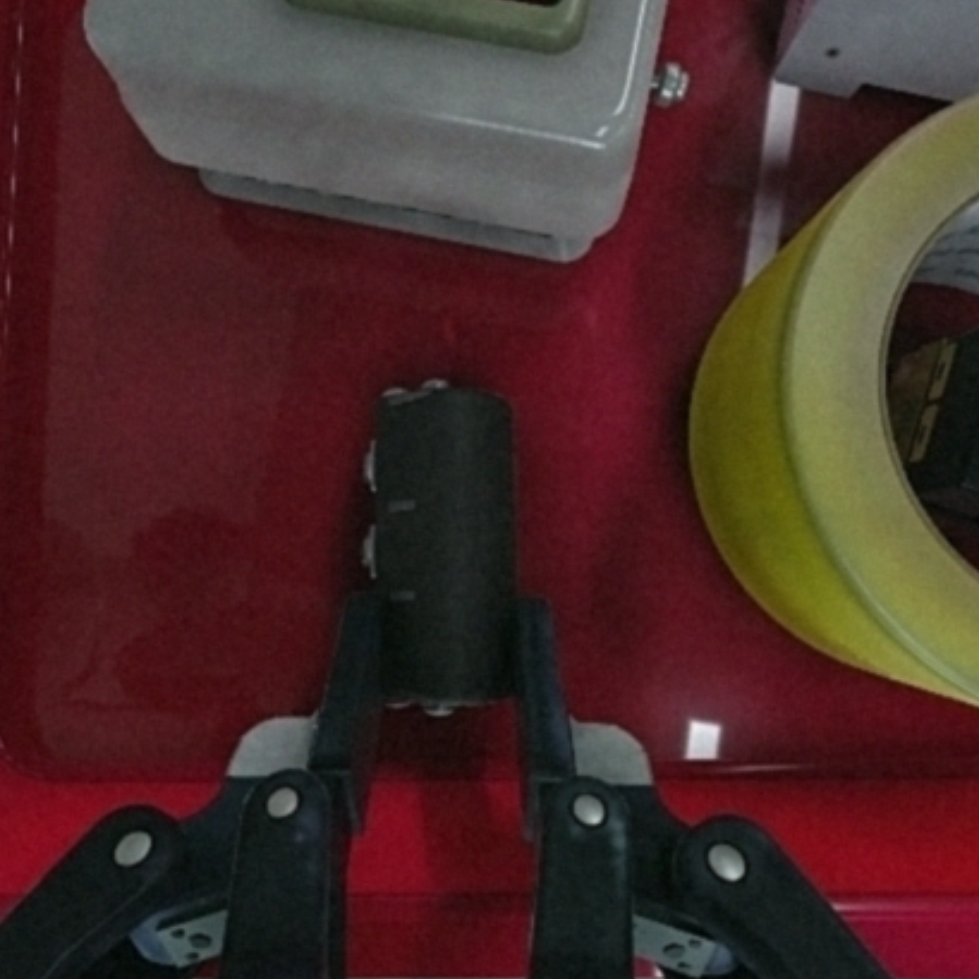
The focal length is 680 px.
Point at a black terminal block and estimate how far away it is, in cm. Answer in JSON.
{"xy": [441, 487], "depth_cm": 12.7}
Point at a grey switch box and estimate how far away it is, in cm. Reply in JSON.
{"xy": [424, 49], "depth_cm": 11.5}
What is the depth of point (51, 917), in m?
0.080
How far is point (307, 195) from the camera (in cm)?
16.3
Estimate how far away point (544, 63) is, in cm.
11.4
